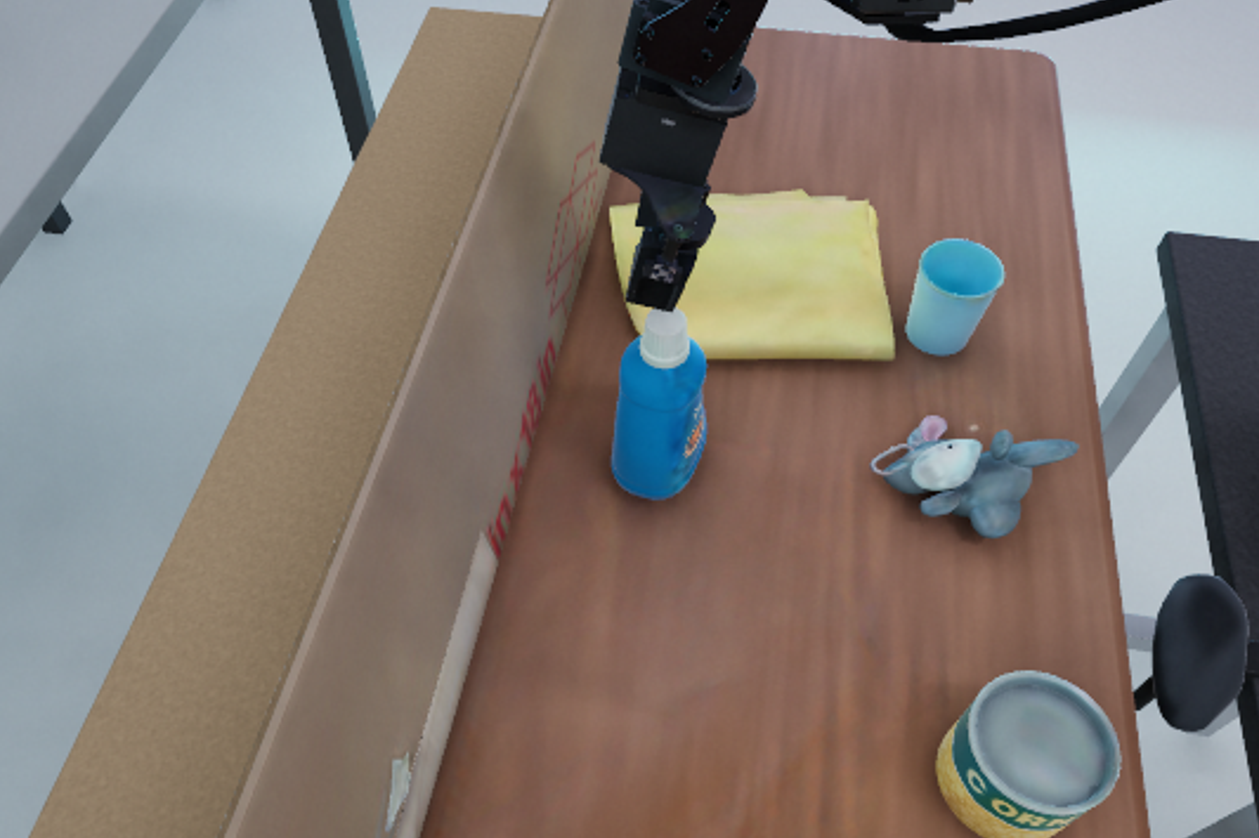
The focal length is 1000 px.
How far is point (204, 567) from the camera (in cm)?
59.4
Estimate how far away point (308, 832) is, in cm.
37.0
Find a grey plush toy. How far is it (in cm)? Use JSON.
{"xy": [969, 494], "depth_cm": 56.0}
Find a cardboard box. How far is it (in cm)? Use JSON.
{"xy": [291, 593], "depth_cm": 58.3}
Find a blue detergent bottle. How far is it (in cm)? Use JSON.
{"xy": [660, 444], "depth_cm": 53.9}
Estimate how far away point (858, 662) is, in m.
0.528
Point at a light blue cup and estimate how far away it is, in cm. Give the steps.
Location: (957, 270)
Edges: (916, 346), (977, 243)
Apparent size = sqrt((977 - 916)^2 + (346 - 243)^2) = 120 px
Real size: about 7.3 cm
Depth = focal length * real size / apparent size = 1000 * 7.3 / 120 = 60.8 cm
